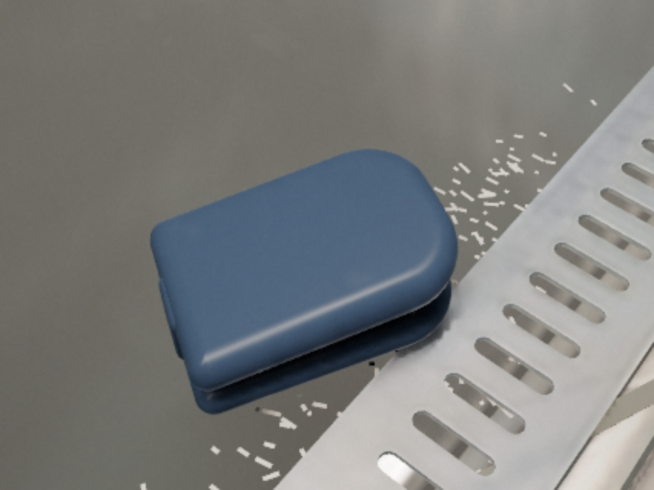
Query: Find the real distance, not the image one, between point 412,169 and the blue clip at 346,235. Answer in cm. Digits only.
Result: 2.3
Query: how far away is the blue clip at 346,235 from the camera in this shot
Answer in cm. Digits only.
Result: 16.5
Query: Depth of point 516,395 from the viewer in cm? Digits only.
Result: 16.6
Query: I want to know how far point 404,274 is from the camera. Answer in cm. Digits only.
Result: 15.8
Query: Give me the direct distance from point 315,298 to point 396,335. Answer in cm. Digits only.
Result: 2.1
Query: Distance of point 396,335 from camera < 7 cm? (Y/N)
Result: N
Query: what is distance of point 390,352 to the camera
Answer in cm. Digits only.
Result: 16.8
